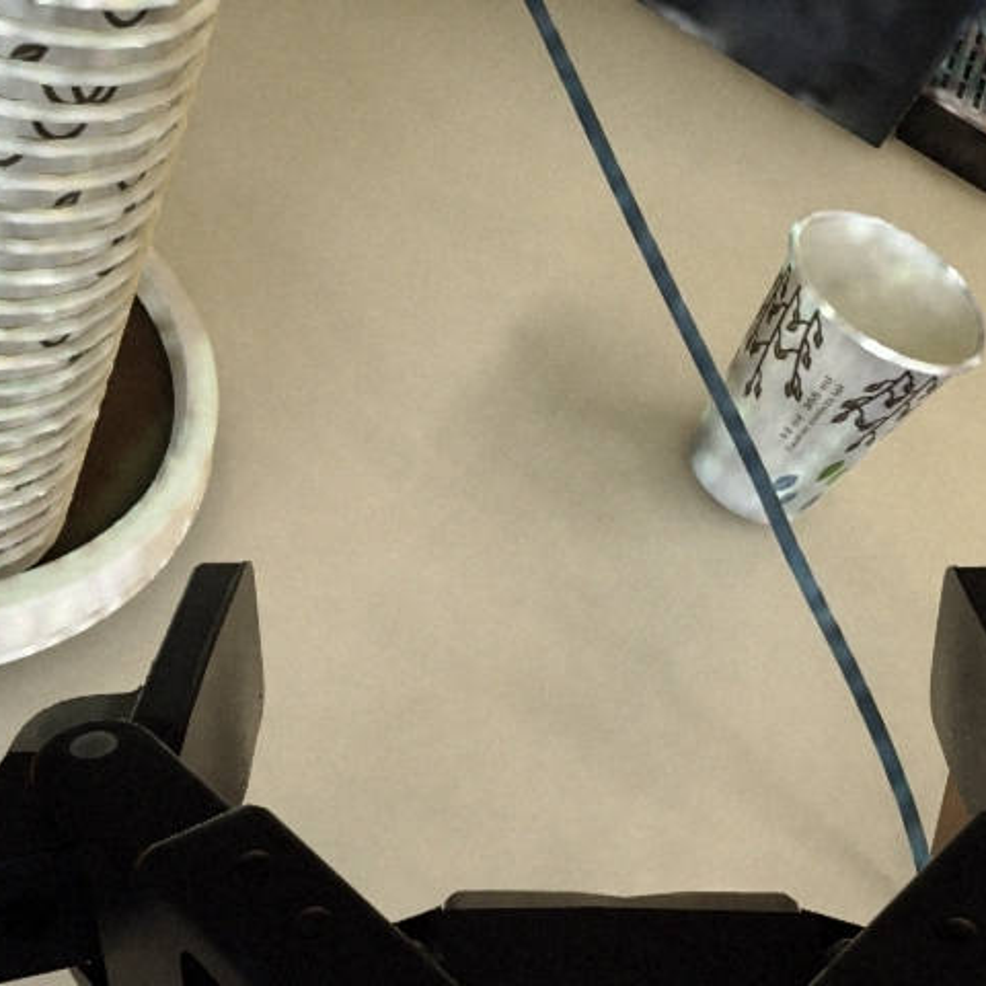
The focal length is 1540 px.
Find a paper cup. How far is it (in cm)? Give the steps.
Pixel: (826, 395)
Edge pixels: (774, 281), (897, 425)
Size in pixels = sqrt((897 - 774)^2 + (425 - 281)^2) = 189 px
Real size: about 7.4 cm
Distance = focal length * real size / size in pixels = 1540 * 7.4 / 189 = 60.3 cm
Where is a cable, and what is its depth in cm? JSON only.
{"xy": [705, 362], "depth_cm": 52.3}
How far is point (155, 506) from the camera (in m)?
0.48
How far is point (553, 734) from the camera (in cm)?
53.3
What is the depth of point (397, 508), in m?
0.57
